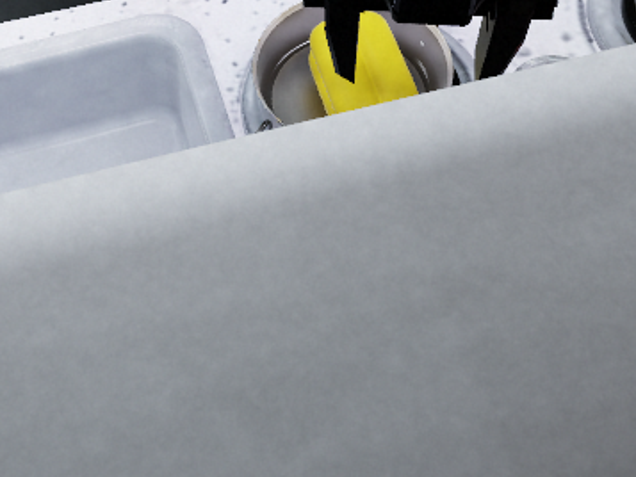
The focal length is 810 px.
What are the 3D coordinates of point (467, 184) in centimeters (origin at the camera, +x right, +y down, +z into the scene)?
(3.5, -1.3, 19.3)

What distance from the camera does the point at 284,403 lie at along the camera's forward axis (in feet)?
0.552

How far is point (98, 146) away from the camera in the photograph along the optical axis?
0.502m

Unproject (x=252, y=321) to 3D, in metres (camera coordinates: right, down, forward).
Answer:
(-0.015, 0.018, 0.176)

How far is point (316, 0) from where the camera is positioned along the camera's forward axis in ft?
1.083

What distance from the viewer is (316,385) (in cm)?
17.0

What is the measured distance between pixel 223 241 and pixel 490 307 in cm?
6.1

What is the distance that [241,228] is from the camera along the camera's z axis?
18.6 centimetres

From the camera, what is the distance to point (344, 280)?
0.595ft

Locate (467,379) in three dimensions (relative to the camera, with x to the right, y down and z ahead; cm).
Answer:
(3.1, 3.0, 17.2)

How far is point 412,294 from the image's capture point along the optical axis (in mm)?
180

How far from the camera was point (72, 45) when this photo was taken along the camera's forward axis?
45.1 centimetres

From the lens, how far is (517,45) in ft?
1.090
